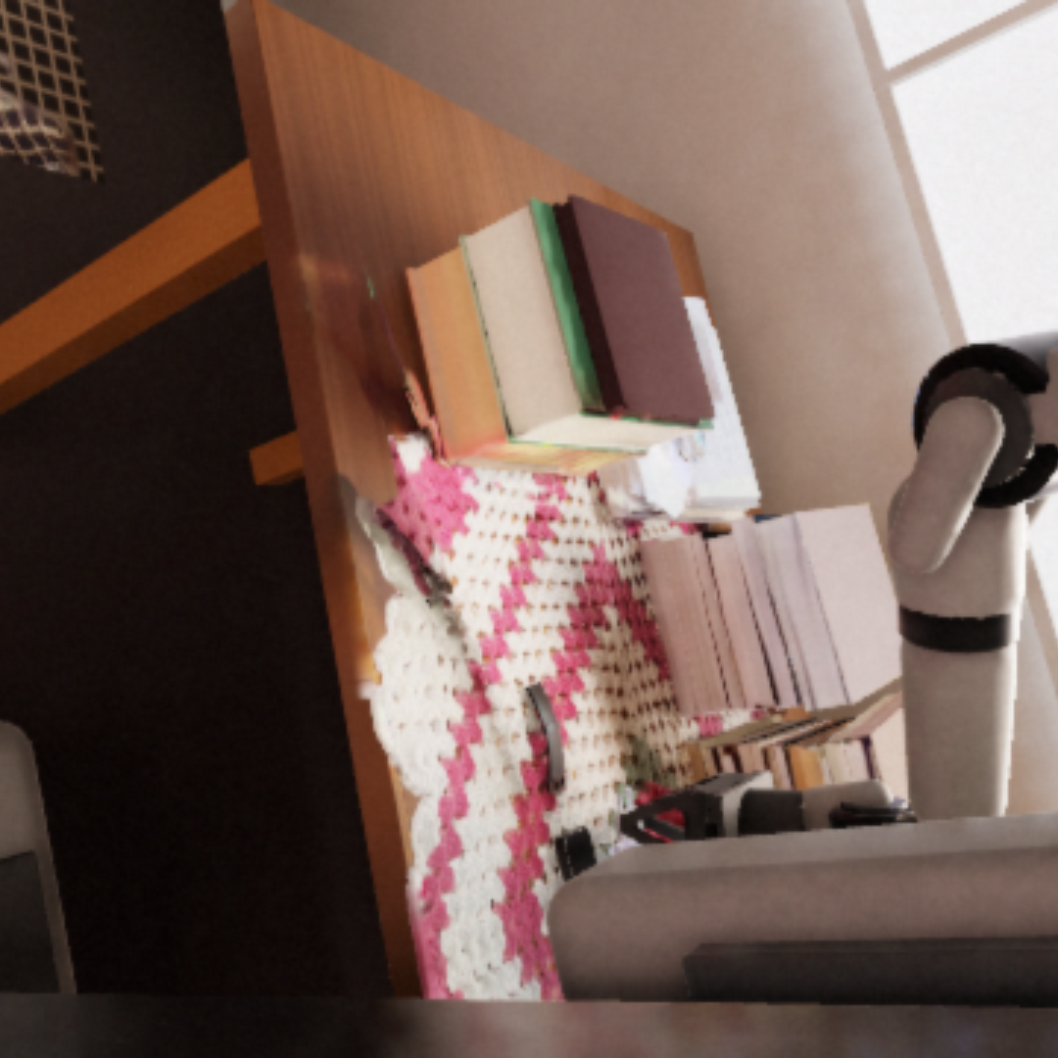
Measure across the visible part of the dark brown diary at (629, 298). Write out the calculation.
Real size ≈ 17.2 cm
Edge pixels: (604, 206), (663, 422)
Size in pixels = sqrt((663 - 604)^2 + (422 - 206)^2) = 224 px
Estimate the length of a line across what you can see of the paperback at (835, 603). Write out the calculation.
Real size ≈ 17.1 cm
Edge pixels: (810, 511), (862, 699)
Size in pixels = sqrt((862 - 810)^2 + (699 - 511)^2) = 195 px
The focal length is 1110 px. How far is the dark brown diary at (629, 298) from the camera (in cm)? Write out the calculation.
Depth = focal length * real size / size in pixels = 1110 * 17.2 / 224 = 85.2 cm
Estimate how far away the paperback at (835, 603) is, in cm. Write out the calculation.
Depth = focal length * real size / size in pixels = 1110 * 17.1 / 195 = 97.3 cm
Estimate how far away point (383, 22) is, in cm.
183.7
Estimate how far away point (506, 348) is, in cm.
81.5
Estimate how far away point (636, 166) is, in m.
1.57
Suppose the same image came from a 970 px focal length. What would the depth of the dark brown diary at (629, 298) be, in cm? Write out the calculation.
Depth = focal length * real size / size in pixels = 970 * 17.2 / 224 = 74.5 cm
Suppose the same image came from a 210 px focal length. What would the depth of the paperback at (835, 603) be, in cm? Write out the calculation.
Depth = focal length * real size / size in pixels = 210 * 17.1 / 195 = 18.4 cm
